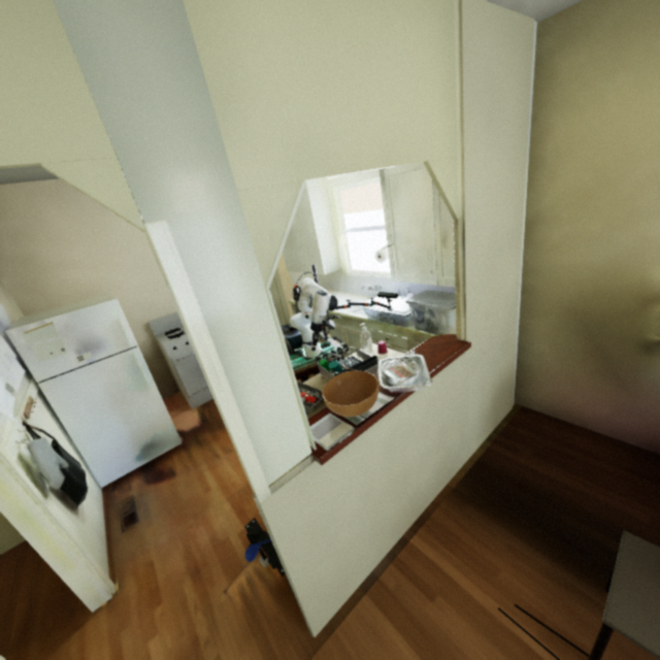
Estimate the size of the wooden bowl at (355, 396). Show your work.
True span: about 28.8 cm
Opposite edges: (321, 393), (378, 393)
Apparent span = 378 - 321 = 57 px
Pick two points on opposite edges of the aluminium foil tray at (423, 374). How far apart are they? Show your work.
True span: about 26.3 cm
Opposite edges: (378, 376), (427, 371)
Apparent span = sqrt((427 - 378)^2 + (376 - 371)^2) = 49 px
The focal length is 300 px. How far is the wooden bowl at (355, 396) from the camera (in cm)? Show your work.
Distance = focal length * true span / apparent span = 300 * 28.8 / 57 = 151.6 cm
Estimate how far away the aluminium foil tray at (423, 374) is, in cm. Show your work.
Distance = focal length * true span / apparent span = 300 * 26.3 / 49 = 161.0 cm
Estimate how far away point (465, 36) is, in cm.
139.6
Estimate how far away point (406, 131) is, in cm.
130.8
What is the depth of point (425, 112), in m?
1.356
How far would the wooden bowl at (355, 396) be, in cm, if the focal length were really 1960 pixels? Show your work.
Distance = focal length * true span / apparent span = 1960 * 28.8 / 57 = 990.3 cm
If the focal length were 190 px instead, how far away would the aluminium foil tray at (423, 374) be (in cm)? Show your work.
Distance = focal length * true span / apparent span = 190 * 26.3 / 49 = 102.0 cm
